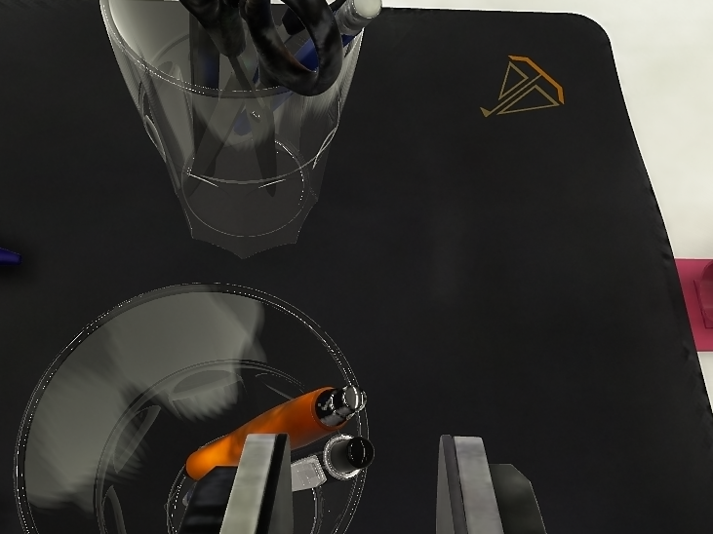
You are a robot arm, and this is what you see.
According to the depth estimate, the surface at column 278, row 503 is 4.5 in from the camera.
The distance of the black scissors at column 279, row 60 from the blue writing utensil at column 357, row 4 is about 1.7 in.
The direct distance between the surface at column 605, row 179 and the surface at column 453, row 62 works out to 3.7 in.
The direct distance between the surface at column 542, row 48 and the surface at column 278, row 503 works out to 13.2 in.
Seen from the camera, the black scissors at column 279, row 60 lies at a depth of 8.5 in.
